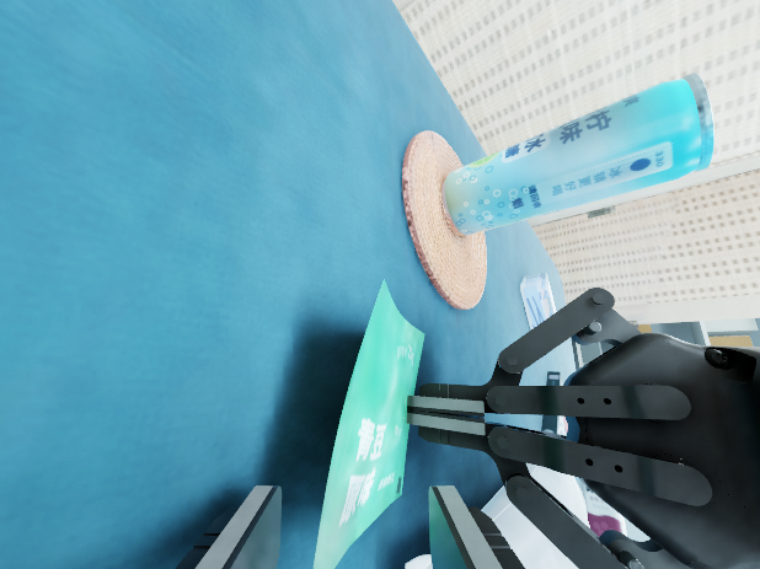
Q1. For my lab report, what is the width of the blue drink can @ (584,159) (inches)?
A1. The blue drink can @ (584,159): about 2.2 inches.

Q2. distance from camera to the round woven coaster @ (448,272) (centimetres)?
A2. 22.9 centimetres.

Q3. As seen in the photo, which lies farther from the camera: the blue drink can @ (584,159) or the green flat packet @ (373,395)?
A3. The blue drink can, I'd say.

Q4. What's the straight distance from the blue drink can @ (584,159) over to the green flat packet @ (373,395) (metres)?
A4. About 0.191 metres.

